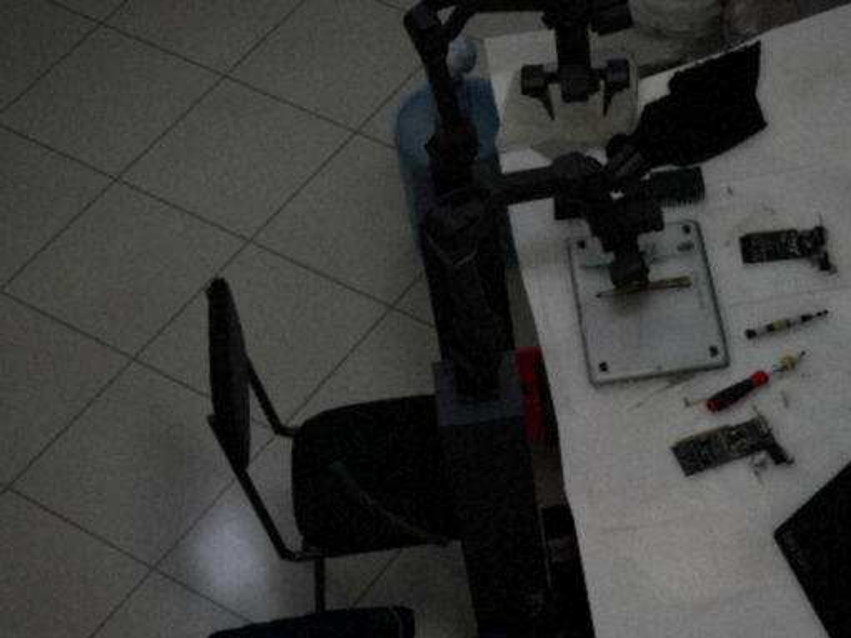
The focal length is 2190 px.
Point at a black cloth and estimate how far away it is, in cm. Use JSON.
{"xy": [716, 109], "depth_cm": 391.8}
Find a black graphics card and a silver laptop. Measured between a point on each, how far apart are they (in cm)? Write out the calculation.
Black graphics card: at (711, 450), depth ≈ 343.3 cm
Silver laptop: at (671, 317), depth ≈ 360.0 cm
Gap in the image plane ≈ 22.2 cm
Depth gap = 360.0 - 343.3 = 16.7 cm
Distance = sqrt(gap in the image plane^2 + depth gap^2) = sqrt(22.2^2 + 16.7^2) = 27.8 cm
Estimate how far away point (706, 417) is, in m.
3.484
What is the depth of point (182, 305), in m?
4.839
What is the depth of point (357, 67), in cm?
528.9
